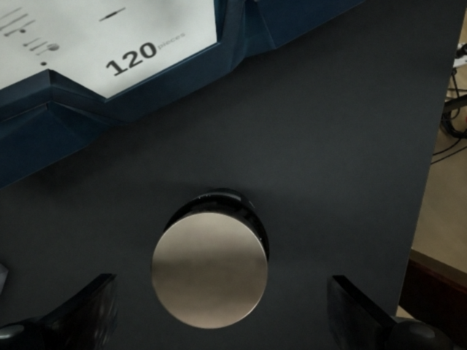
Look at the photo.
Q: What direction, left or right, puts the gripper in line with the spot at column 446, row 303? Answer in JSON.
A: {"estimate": "right"}
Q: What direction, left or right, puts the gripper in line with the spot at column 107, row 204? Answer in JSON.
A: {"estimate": "left"}
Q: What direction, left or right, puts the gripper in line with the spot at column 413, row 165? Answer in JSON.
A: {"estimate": "right"}
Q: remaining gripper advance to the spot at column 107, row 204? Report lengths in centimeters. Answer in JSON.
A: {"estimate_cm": 12.2}
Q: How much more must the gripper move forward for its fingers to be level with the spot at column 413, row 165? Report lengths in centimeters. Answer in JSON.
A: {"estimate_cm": 11.9}
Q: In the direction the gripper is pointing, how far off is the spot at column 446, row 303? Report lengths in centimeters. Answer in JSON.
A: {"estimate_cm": 21.7}
